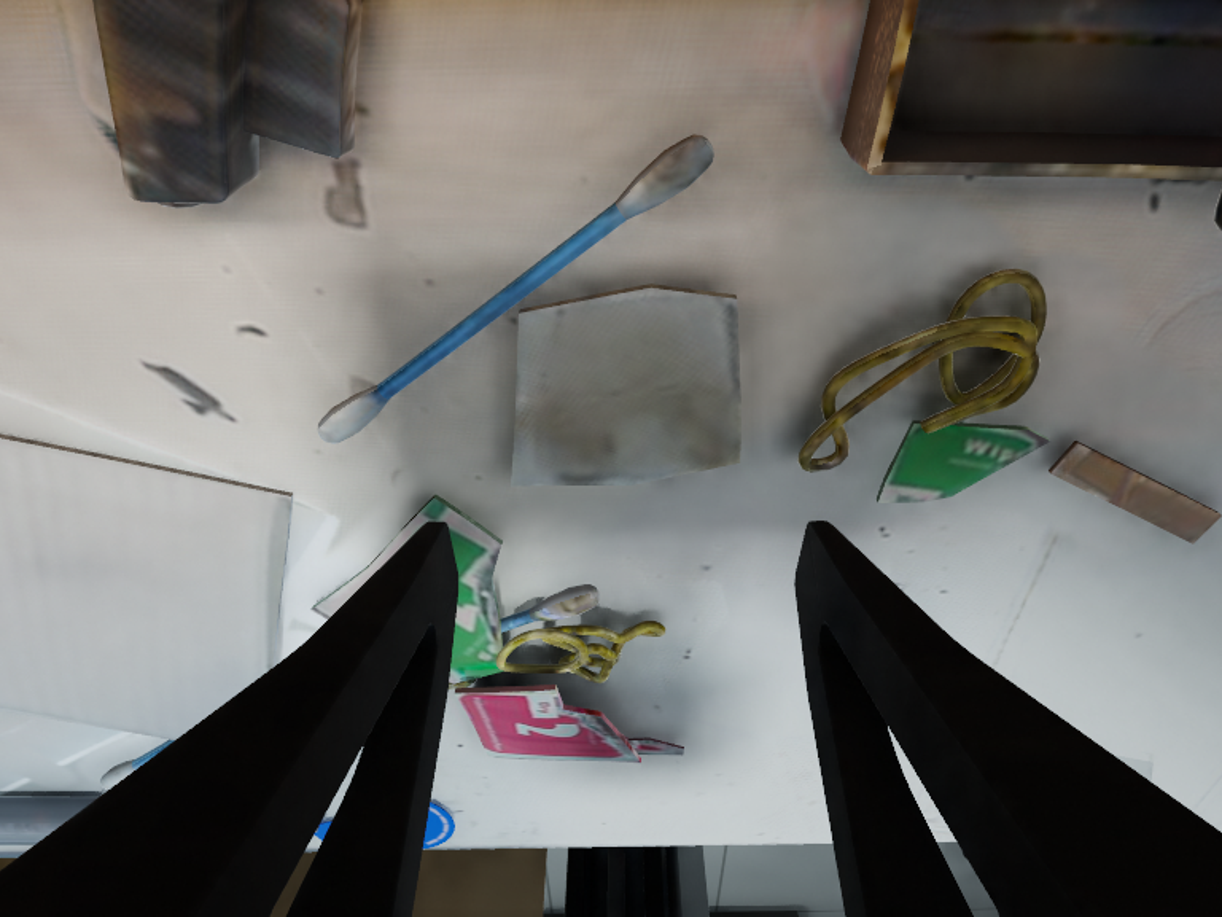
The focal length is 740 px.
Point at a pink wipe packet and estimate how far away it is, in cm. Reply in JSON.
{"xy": [500, 728], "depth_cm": 17.6}
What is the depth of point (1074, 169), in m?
0.093
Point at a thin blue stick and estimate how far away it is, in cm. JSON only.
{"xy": [653, 180], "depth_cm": 10.5}
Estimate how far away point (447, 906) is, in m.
0.925
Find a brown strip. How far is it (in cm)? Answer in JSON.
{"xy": [1183, 522], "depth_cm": 14.7}
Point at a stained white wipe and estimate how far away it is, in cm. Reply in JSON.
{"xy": [600, 389], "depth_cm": 12.7}
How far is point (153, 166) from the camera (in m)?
0.096
